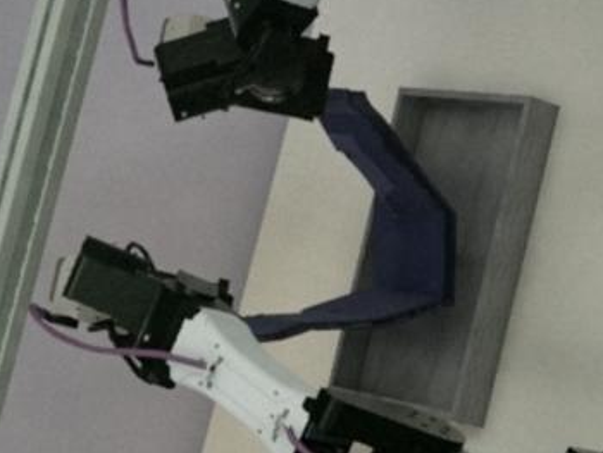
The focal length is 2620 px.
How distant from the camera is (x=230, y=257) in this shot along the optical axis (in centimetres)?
288.5

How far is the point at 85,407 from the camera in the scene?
2.795 meters

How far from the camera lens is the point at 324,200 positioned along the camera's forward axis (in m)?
2.802

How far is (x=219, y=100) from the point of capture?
89.16 inches

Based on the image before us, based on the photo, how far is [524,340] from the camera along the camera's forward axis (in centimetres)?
250.7

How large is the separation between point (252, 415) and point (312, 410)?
0.074m

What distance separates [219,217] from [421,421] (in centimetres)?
91.2

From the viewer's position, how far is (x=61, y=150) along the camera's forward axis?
4.942ft

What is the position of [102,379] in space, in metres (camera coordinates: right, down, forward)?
(-0.213, 0.164, 2.804)

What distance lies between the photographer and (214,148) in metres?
2.856

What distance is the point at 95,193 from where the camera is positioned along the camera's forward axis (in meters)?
2.773

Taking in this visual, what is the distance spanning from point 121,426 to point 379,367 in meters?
0.328

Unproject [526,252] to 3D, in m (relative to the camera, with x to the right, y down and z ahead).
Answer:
(0.218, 0.025, 2.534)
